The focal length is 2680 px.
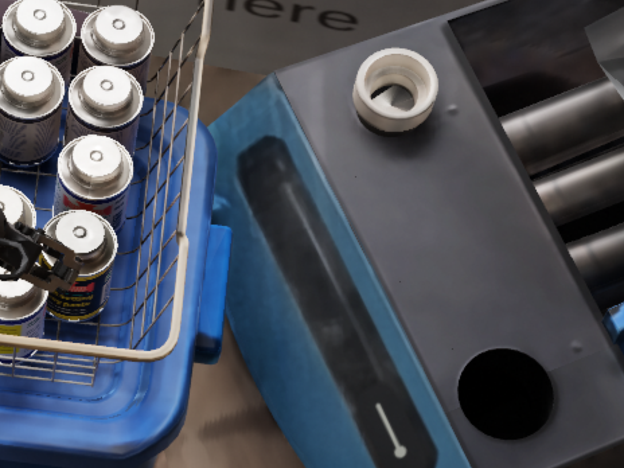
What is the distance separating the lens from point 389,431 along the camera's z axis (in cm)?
241.8

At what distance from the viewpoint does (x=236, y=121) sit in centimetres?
254.0

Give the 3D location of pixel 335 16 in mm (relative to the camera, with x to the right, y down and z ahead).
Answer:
(29, -264, 3262)

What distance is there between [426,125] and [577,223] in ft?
1.289

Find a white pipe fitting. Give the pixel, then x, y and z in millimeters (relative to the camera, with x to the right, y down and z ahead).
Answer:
(416, 97), at (97, -127, 2509)

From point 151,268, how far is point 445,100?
0.331 meters

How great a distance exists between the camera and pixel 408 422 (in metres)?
2.410

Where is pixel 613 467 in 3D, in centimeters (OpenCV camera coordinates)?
(27.8, 21.5, 247.9)

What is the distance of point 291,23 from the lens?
10.795 feet

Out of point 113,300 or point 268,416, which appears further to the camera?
point 268,416

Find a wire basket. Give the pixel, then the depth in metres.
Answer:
(183, 240), 2.243 metres

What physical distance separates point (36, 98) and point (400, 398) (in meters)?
0.422

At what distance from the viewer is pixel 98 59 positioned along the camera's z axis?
7.898ft

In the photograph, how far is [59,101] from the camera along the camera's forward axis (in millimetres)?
2378

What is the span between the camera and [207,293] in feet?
7.882

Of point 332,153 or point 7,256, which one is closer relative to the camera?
point 7,256

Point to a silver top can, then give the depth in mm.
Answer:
(35, 110), 2370 mm

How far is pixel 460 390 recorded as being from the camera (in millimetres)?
2507

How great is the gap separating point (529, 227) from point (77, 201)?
42.9cm

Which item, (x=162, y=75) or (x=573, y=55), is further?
(x=162, y=75)
